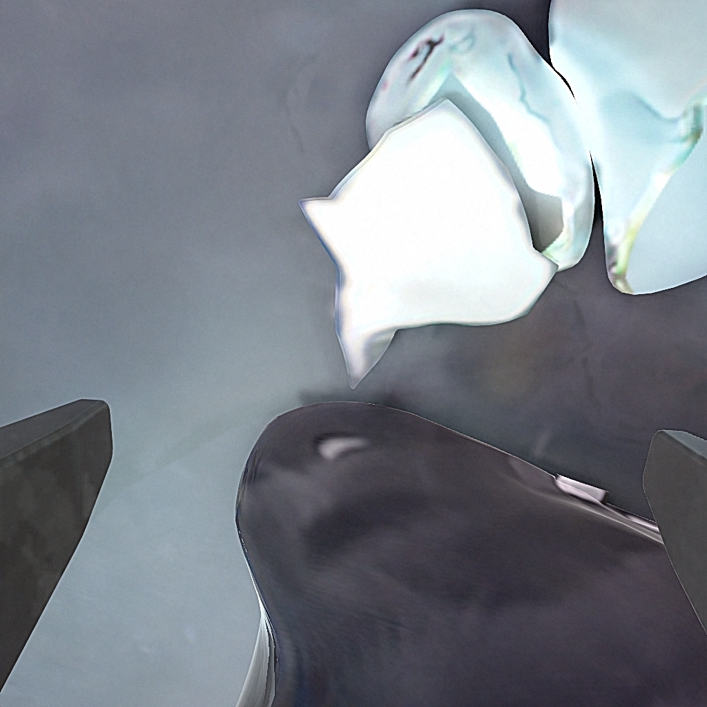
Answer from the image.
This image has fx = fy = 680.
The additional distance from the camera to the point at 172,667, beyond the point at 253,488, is 83 millimeters.
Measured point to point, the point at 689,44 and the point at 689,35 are 2 millimeters apart.
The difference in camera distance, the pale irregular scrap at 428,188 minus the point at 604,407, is -34 millimeters.
